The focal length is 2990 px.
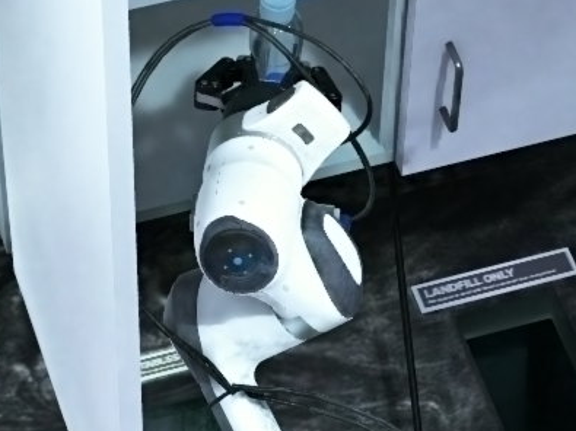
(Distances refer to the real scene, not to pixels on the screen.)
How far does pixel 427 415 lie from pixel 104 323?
1.036 meters

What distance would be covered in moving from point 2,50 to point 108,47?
0.539m

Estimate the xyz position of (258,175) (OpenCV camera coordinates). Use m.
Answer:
(-0.025, -0.034, 2.563)

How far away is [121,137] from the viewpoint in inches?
84.22

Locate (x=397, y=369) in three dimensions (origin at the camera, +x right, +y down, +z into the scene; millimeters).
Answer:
(124, 175, 3396)

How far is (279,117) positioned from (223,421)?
0.271m

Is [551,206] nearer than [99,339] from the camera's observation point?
No

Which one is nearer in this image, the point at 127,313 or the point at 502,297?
the point at 127,313

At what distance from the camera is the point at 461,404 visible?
3.369 metres

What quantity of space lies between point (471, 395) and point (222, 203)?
90.7cm

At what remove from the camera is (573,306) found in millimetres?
3454

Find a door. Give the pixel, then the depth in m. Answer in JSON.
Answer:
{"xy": [44, 131], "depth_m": 2.446}

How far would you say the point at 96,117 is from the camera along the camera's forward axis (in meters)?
2.156

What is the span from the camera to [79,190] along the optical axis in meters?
2.331

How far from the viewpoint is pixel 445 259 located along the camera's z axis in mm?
3491

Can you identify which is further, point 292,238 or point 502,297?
point 502,297

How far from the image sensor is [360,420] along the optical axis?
132.00 inches

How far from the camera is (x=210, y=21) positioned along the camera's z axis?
2701 mm
